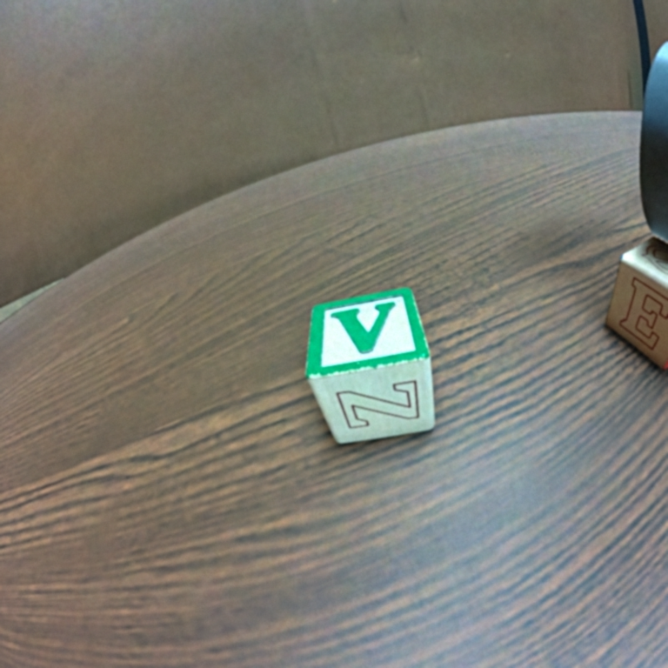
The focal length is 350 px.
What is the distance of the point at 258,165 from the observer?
0.411 meters

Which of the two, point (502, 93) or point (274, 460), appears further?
point (502, 93)

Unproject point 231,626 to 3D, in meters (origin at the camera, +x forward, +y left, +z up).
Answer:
(0.062, 0.025, -0.073)

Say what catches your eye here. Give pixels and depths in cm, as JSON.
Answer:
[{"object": "block", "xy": [357, 346], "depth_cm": 8.3}]

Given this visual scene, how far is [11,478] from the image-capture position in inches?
4.54

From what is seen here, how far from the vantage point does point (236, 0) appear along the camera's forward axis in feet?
0.892

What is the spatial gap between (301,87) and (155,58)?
193 millimetres

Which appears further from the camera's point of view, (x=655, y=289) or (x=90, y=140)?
(x=90, y=140)

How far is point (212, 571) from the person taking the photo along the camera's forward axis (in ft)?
0.245

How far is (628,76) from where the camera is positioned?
0.459 metres

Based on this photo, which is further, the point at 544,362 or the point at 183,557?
the point at 544,362

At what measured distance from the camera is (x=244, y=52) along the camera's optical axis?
0.319 m

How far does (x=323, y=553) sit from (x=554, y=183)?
274 millimetres

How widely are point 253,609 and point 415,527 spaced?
0.150ft

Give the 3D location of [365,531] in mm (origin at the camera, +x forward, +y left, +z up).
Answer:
(77, -8, -49)

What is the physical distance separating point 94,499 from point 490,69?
681mm

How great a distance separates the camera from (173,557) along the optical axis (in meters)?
0.079

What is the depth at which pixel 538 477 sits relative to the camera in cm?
7.3
